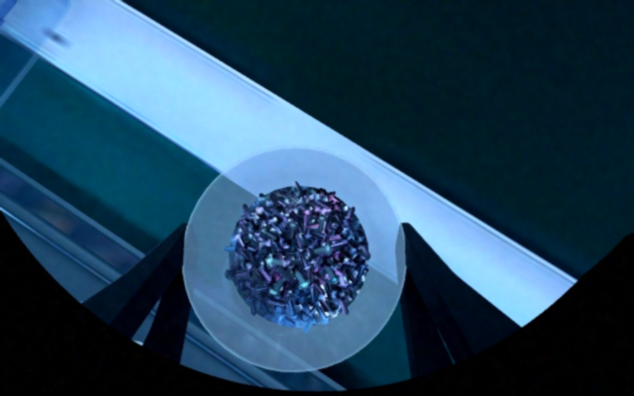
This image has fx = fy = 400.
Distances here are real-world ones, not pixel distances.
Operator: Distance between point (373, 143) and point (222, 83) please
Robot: ~89 millimetres
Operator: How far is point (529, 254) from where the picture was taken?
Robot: ~206 millimetres
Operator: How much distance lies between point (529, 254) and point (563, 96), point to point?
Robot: ~95 millimetres
